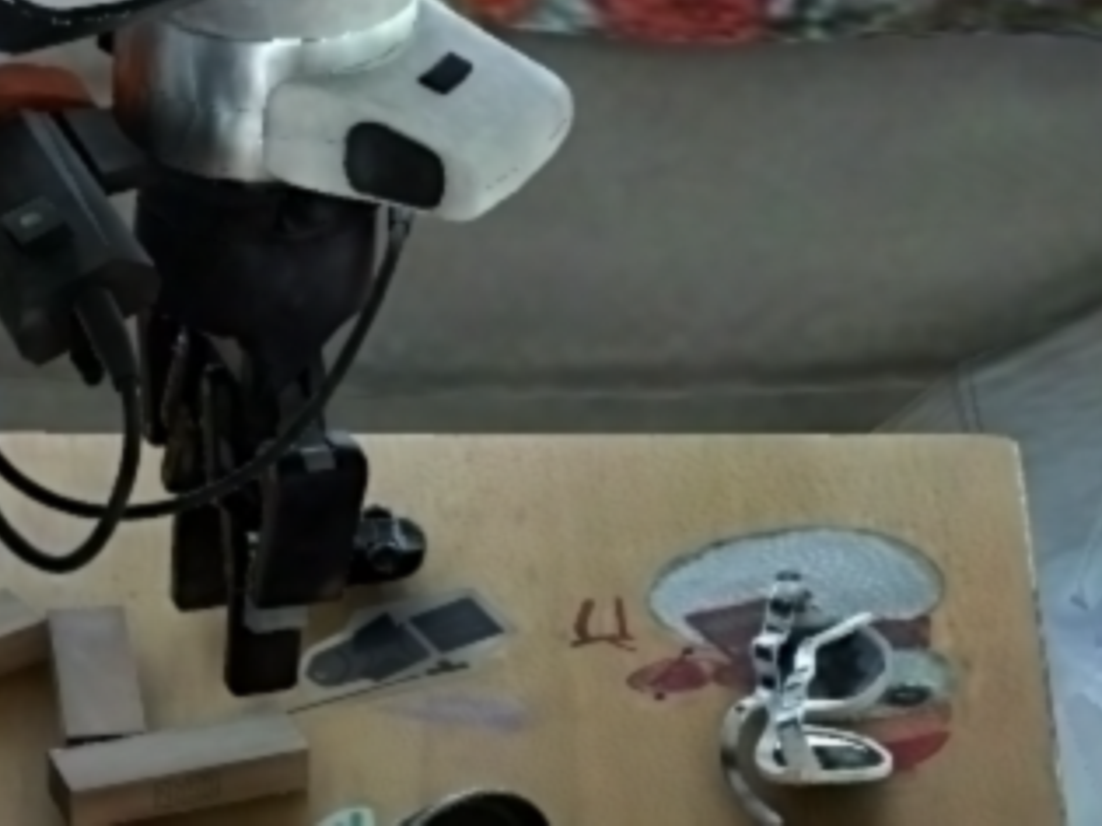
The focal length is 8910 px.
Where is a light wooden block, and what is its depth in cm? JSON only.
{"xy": [131, 771], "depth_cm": 268.9}
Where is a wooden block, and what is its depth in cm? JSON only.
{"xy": [89, 701], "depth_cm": 272.4}
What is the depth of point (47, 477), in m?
2.873
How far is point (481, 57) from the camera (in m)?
2.588
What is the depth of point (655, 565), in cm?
282.7
